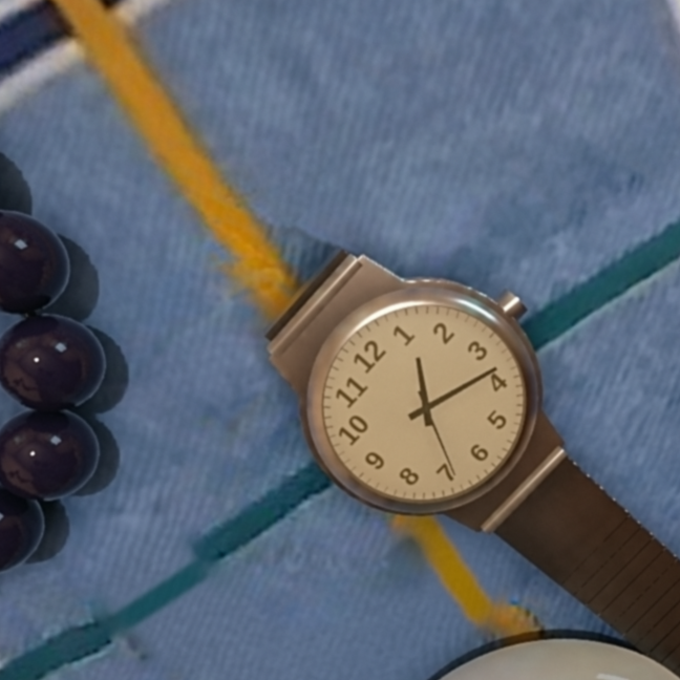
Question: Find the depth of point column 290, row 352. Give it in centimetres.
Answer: ~10.4 cm

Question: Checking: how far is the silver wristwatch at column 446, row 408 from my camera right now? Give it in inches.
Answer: ~4.0 in

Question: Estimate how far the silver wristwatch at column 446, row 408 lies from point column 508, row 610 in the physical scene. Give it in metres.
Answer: ~0.049 m

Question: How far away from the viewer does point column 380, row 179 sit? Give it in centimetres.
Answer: ~11.0 cm

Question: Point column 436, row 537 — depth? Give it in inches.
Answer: ~4.7 in

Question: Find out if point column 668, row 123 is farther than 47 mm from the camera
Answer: yes

